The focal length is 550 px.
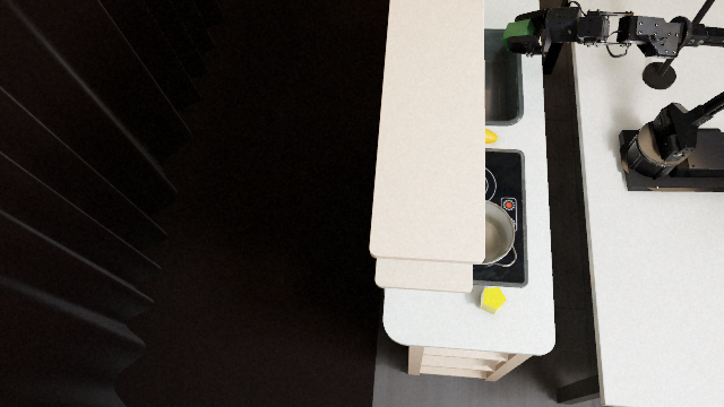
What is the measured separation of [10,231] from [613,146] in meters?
1.22

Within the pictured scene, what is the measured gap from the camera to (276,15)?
1.97 m

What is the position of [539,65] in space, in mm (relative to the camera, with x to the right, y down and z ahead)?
(371, -290, 1143)

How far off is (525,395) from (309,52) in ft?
4.19

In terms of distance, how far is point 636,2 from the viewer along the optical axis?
1336 millimetres

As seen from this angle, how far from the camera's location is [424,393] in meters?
1.42

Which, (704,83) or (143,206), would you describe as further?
(143,206)

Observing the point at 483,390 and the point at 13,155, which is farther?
the point at 483,390

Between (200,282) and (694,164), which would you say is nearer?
(694,164)

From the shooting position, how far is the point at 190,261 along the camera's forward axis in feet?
5.28

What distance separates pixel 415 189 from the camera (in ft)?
2.00

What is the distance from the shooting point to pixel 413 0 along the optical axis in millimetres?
720

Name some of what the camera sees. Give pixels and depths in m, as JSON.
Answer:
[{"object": "green block", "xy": [517, 31], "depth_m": 0.855}, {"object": "yellow block", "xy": [497, 296], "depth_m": 0.915}]

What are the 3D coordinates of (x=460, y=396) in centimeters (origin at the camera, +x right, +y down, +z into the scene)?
(25.6, 49.9, 141.1)

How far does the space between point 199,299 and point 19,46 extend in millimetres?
799

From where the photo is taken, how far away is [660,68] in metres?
1.22

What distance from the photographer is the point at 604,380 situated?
3.264 feet

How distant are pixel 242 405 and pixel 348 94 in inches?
39.55
